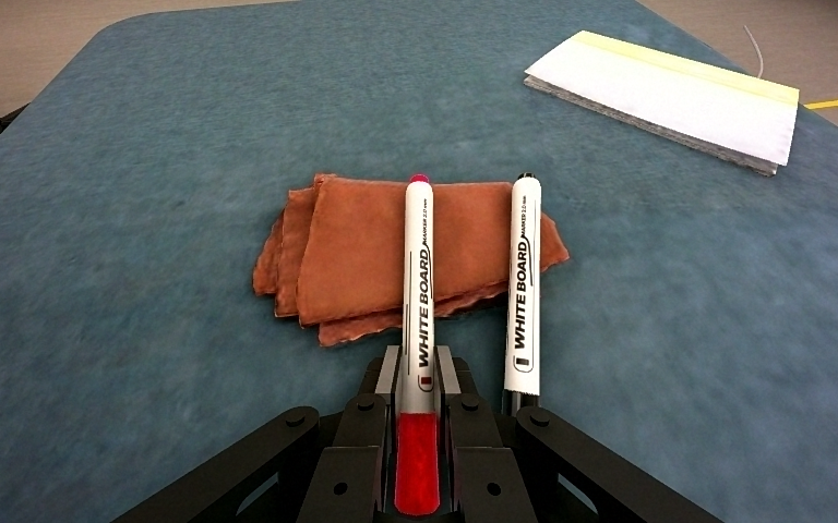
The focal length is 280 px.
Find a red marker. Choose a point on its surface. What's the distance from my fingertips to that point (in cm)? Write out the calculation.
Where the fingertips would meet: at (418, 374), depth: about 12.0 cm
Red marker: at (421, 286), depth: about 12.8 cm
Forward = object depth - fingertip depth = 12.8 - 12.0 = 0.8 cm
Right of the fingertips: about 0.2 cm
Down from the fingertips: about -3.7 cm
Distance = sqrt(forward^2 + right^2 + down^2) = sqrt(0.8^2 + 0.2^2 + (-3.7)^2) = 3.8 cm
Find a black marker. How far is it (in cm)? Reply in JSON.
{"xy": [516, 339], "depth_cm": 12.4}
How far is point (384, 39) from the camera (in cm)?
32.4
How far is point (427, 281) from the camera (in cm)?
13.0
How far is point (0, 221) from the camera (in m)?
0.186
